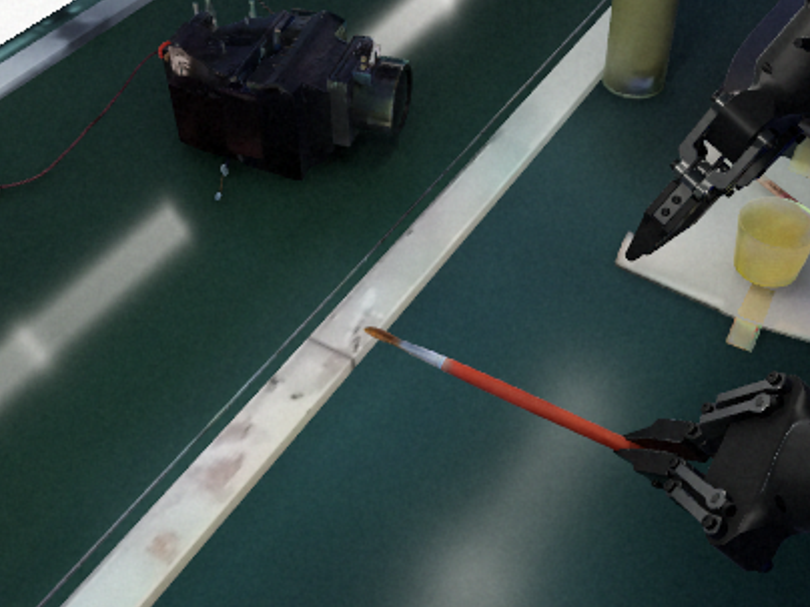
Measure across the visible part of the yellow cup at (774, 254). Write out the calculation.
True size ≈ 7.3 cm
Edge pixels: (771, 286), (782, 198)
Size in pixels = sqrt((782 - 771)^2 + (286 - 198)^2) = 89 px
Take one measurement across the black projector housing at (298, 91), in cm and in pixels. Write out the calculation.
True size ≈ 23.9 cm
Edge pixels: (158, 48), (404, 124)
Size in pixels = sqrt((404 - 158)^2 + (124 - 48)^2) = 257 px
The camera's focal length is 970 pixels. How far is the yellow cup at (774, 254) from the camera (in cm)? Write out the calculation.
Depth = focal length * true size / size in pixels = 970 * 7.3 / 89 = 79.6 cm
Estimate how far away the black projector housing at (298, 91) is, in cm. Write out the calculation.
Depth = focal length * true size / size in pixels = 970 * 23.9 / 257 = 90.2 cm
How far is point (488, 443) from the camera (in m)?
0.687
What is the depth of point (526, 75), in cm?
101.5
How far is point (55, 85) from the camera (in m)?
1.034
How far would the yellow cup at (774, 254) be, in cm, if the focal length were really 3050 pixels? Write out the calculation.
Depth = focal length * true size / size in pixels = 3050 * 7.3 / 89 = 250.2 cm
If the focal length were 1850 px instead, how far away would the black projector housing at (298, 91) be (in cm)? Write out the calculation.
Depth = focal length * true size / size in pixels = 1850 * 23.9 / 257 = 172.0 cm
